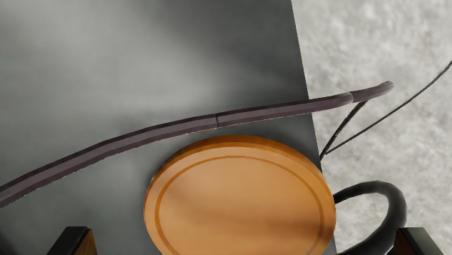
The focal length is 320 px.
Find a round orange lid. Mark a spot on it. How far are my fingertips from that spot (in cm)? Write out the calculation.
Where the fingertips would meet: at (246, 222), depth ≈ 10.7 cm
Round orange lid: at (202, 190), depth ≈ 10.9 cm
Ahead = object depth − fingertip depth = 10.9 − 10.7 = 0.2 cm
Right of the fingertips ≈ -1.5 cm
Down from the fingertips ≈ -1.0 cm
Total distance = √(ahead² + right² + down²) = √(0.2² + (-1.5)² + (-1.0)²) = 1.8 cm
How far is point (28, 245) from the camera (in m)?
0.132
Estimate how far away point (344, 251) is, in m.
0.111
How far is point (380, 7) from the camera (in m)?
0.921
